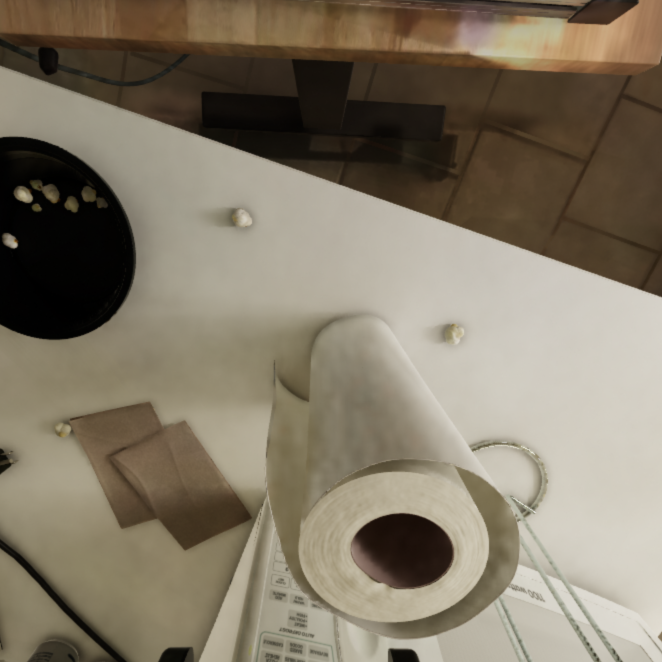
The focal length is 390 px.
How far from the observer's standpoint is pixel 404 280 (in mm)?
425

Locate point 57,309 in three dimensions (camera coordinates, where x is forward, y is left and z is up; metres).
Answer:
(0.404, 0.292, 0.022)

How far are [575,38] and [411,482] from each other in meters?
0.433

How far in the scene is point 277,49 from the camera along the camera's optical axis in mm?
374

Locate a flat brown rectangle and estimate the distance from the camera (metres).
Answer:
[189,512], 0.491 metres

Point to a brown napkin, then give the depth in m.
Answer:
(130, 425), 0.459 m

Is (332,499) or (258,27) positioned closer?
(332,499)

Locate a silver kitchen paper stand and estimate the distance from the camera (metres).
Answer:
[534,455], 0.477 metres

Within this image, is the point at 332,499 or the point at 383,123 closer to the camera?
the point at 332,499

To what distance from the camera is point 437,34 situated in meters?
0.369

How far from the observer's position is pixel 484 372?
0.455 m

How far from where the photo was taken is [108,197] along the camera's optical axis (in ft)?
1.127

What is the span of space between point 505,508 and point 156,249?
0.389 m

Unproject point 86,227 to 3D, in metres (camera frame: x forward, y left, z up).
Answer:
(0.398, 0.254, 0.107)

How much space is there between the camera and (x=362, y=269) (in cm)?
42.1

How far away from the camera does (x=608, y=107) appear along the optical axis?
42.43 inches

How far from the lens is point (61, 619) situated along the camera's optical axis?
1.768 feet

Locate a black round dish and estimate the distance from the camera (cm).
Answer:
(42, 278), 41.0 cm

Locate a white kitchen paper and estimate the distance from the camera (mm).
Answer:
(404, 494), 165 mm

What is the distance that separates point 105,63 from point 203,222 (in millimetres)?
958

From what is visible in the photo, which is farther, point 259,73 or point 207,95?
point 259,73

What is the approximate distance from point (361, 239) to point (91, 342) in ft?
1.065
